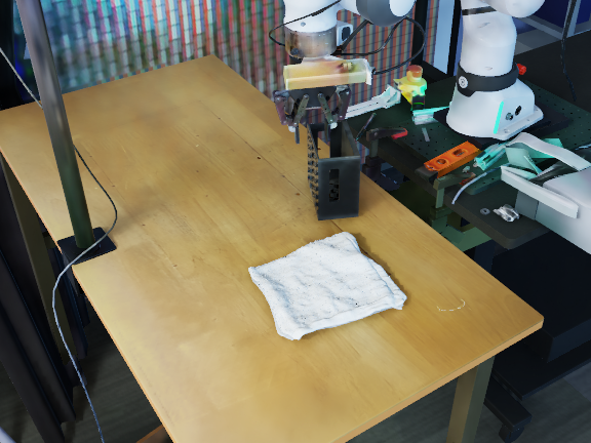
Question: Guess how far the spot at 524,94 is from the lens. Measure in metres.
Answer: Around 1.66 meters.

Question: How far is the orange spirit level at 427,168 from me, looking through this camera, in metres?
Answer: Around 1.59 meters.

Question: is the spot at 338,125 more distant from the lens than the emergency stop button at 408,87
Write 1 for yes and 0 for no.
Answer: 0

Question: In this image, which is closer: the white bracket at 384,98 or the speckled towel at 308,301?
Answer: The speckled towel.

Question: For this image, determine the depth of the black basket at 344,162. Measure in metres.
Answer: Around 1.35 meters.

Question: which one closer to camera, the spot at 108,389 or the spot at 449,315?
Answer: The spot at 449,315.

